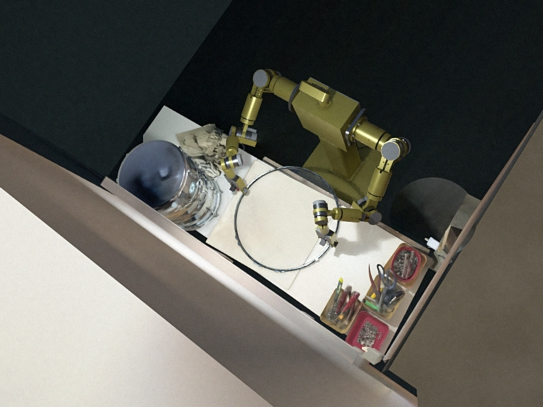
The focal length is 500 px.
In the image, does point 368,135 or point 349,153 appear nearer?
point 368,135

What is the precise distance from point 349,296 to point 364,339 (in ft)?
0.718

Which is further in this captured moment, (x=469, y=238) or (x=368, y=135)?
(x=469, y=238)

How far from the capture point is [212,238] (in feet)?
9.289

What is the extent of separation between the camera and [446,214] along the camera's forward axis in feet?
8.921

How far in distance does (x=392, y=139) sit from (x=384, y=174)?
0.171 metres

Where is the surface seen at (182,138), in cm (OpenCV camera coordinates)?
(-54.2, -40.0, 302.3)

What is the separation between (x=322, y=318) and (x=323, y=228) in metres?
0.495

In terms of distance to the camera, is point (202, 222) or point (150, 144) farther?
point (202, 222)

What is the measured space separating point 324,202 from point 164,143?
886 millimetres

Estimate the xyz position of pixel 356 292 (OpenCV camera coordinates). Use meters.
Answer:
(0.420, 0.441, 2.460)

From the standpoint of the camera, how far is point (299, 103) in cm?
247.1

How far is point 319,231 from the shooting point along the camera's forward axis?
2.420 meters

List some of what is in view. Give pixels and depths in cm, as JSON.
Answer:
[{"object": "cream board", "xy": [225, 238], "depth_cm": 281.0}, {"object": "metal drum", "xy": [151, 170], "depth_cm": 252.2}, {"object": "chrome drum", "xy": [210, 204], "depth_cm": 279.0}]

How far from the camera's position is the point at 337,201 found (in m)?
2.686

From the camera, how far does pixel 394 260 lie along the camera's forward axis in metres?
2.479

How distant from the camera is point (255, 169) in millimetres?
2885

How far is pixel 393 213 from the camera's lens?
2799mm
